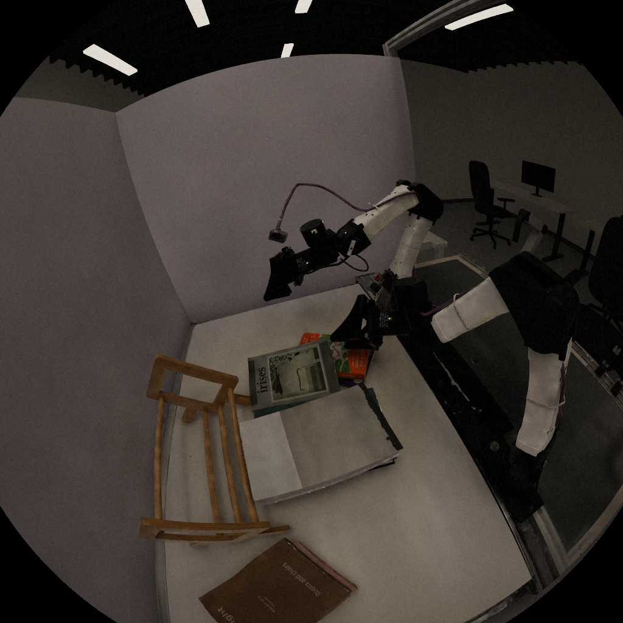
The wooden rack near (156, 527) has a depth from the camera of 20.2 centimetres.
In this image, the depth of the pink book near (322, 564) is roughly 27.5 centimetres.
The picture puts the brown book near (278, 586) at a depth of 22.2 centimetres.
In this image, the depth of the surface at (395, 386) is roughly 60.2 centimetres.
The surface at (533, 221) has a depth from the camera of 69.0 centimetres.
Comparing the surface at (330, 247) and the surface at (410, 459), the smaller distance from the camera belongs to the surface at (410, 459).
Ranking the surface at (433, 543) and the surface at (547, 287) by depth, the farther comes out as the surface at (433, 543).
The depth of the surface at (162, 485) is 45.3 centimetres.
